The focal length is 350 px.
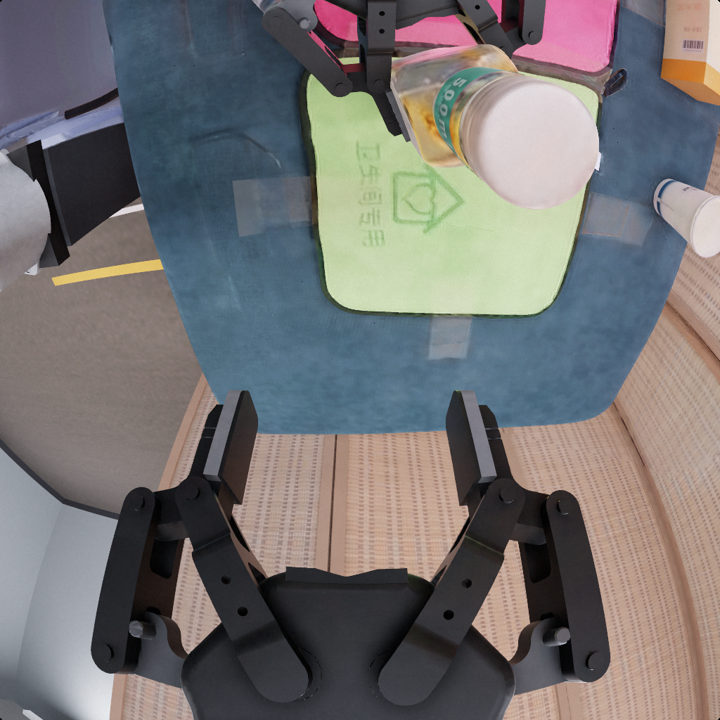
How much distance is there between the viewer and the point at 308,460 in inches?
33.54

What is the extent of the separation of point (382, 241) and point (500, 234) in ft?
0.425

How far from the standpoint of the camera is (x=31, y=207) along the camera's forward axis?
0.831 ft

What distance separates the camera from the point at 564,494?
3.46 inches

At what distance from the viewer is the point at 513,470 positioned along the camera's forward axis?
3.048ft

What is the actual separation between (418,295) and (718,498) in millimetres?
896

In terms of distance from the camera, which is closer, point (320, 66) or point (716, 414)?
point (320, 66)

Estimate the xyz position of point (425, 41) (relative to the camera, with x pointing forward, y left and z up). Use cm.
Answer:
(21.1, -5.7, 27.6)

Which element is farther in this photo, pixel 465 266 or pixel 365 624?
pixel 465 266

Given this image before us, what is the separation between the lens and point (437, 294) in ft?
1.304

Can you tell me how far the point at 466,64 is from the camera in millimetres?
99

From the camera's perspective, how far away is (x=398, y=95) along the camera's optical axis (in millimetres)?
126

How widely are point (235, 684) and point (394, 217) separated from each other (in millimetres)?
365

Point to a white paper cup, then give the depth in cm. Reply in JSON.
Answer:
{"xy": [668, 194], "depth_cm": 25.7}

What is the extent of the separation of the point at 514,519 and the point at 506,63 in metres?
0.171

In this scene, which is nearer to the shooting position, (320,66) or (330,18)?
(320,66)

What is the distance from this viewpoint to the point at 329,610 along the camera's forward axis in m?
0.069

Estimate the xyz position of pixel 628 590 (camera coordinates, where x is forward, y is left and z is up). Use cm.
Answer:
(60.1, -72.7, -62.4)
